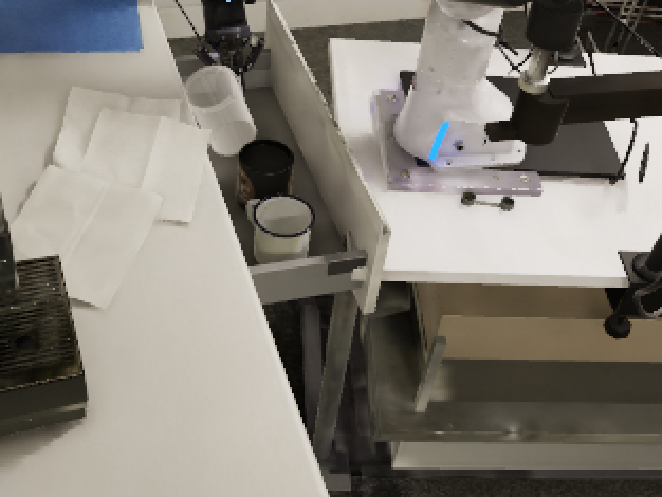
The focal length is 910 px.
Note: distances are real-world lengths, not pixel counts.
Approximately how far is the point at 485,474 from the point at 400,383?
0.33 metres

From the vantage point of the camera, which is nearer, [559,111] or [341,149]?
[559,111]

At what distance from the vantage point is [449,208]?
144.9cm

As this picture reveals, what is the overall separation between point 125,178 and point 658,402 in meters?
1.14

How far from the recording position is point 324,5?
10.257ft

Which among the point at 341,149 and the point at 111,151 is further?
the point at 341,149

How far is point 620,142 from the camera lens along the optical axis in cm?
161.9

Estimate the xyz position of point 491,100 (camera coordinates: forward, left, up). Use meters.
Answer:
(1.468, -0.258, 0.237)

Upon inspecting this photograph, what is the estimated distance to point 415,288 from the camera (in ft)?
5.65

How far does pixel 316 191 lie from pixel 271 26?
0.34m

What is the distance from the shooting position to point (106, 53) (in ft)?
4.54

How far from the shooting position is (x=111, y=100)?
1.29 metres

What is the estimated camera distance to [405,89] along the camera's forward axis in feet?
5.36

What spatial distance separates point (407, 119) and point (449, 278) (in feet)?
0.96

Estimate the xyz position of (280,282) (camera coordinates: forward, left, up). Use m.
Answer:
(1.305, 0.074, -0.049)

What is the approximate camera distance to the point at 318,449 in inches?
71.51

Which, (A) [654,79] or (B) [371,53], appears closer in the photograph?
(A) [654,79]
